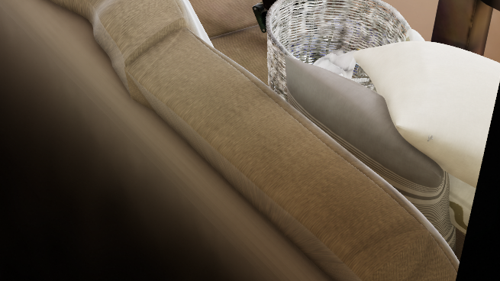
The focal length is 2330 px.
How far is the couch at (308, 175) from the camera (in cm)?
373.3
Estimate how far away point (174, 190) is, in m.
3.856
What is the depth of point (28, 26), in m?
4.174
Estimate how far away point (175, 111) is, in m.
3.833
